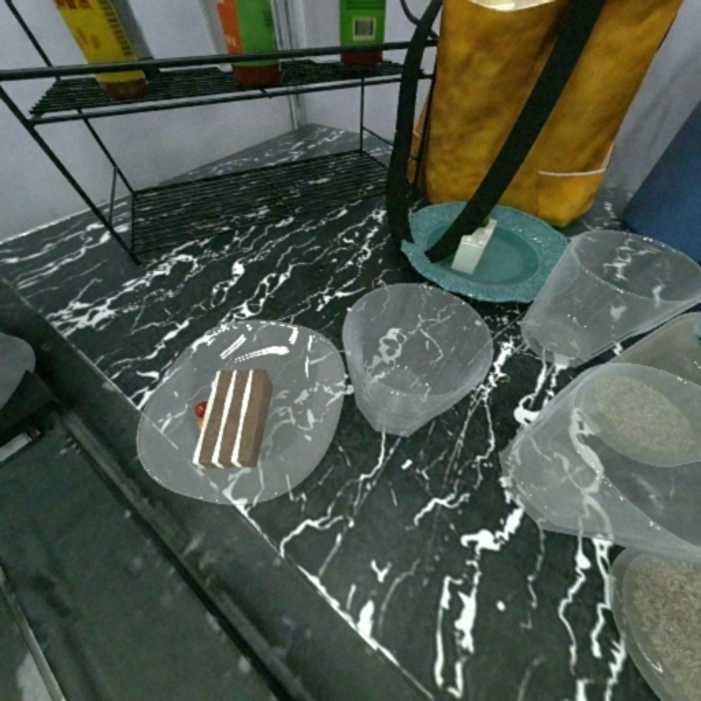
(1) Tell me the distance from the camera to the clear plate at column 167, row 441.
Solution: 18.7 centimeters
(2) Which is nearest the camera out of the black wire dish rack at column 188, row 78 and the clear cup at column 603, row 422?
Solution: the clear cup
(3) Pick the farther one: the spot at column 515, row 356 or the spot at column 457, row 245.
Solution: the spot at column 457, row 245
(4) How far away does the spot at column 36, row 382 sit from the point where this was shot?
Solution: 21.4 centimeters
